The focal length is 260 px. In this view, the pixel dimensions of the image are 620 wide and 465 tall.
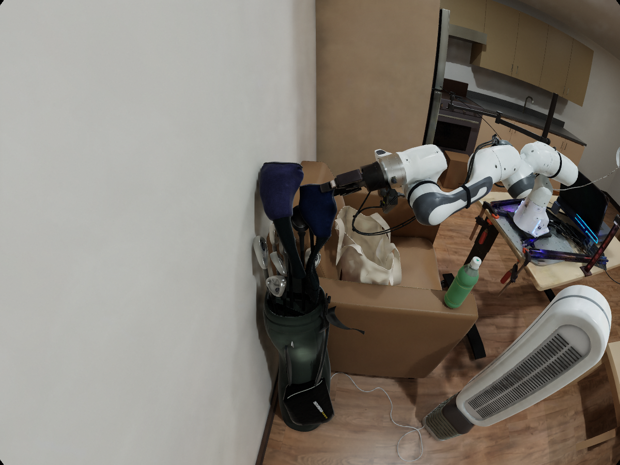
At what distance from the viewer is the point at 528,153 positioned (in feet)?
2.11

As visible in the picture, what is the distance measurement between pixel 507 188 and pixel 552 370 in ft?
1.93

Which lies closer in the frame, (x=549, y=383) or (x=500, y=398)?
(x=549, y=383)

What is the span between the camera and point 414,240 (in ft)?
4.44

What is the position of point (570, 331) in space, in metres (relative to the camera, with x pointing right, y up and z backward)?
(0.603, -0.229, -0.369)

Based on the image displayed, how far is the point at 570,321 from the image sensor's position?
36.1cm

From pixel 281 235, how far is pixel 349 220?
0.51 meters

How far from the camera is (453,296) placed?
28.64 inches

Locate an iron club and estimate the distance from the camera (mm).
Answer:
(274,287), 658 mm

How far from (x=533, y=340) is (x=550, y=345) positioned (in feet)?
0.17

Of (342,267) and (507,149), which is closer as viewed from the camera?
(507,149)

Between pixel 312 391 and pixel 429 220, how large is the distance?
0.71m

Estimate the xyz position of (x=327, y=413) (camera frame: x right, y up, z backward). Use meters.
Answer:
(0.075, -0.767, -0.938)

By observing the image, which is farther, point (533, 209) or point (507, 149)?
point (533, 209)

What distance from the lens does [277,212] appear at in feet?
1.97

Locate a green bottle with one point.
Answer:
(471, 274)

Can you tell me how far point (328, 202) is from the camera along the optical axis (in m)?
0.65

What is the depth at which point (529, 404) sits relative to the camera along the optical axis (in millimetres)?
473

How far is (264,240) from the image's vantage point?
0.73 m

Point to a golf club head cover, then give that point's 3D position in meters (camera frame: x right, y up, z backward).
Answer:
[325, 209], at (0.039, 0.058, -0.648)
